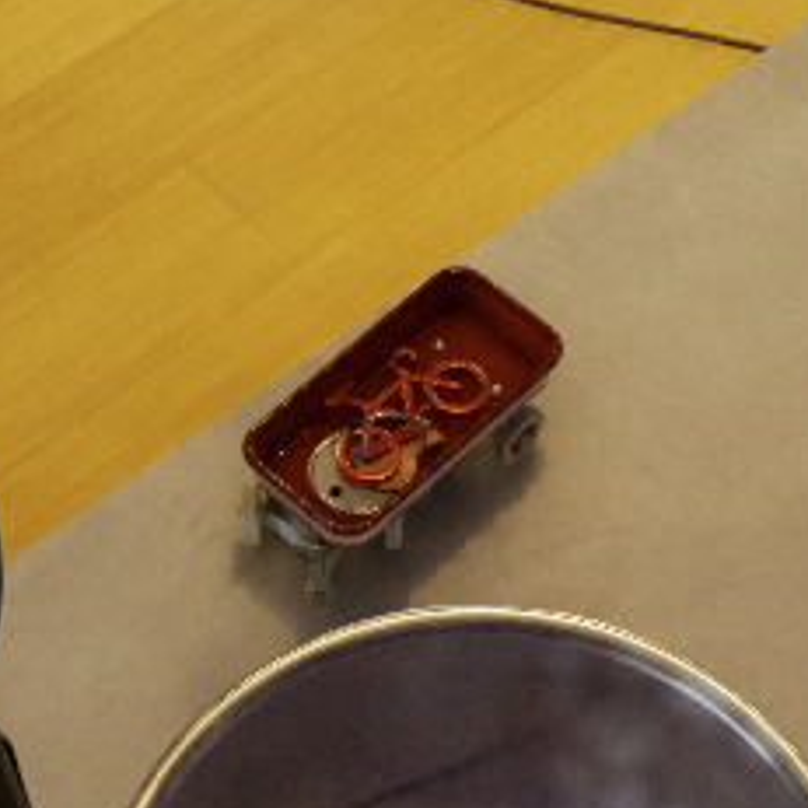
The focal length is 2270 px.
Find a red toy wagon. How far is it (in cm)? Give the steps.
Position in the image: (508, 327)
Opposite edges: (278, 531), (537, 315)
Size in pixels = √((537 - 278)² + (531 - 315)²) = 337 px
Actual size ≈ 10.5 cm
Distance from the camera = focal length × actual size / size in pixels = 2270 × 10.5 / 337 = 70.7 cm
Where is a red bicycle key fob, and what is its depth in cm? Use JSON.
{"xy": [417, 428], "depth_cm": 68.7}
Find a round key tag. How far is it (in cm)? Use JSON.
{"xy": [355, 505], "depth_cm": 68.2}
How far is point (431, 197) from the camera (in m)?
1.766
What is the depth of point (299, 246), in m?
1.739
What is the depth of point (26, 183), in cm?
176.5
